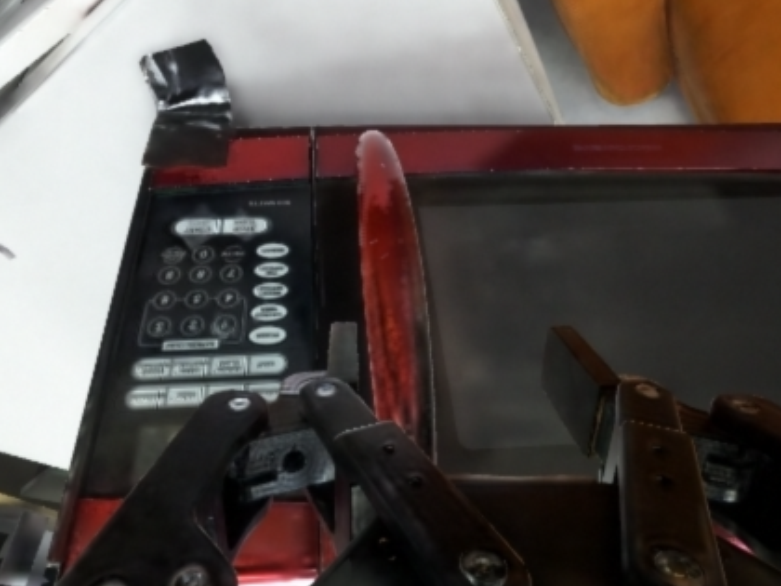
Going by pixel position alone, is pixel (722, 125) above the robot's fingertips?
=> Yes.
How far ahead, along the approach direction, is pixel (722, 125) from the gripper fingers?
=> About 212 mm.
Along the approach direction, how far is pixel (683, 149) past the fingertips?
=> Roughly 189 mm.
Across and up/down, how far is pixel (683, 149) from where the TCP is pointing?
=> 175 mm right and 43 mm up, then it's aligned.
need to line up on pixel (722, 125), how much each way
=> Move 211 mm right and 56 mm up to align with pixel (722, 125).
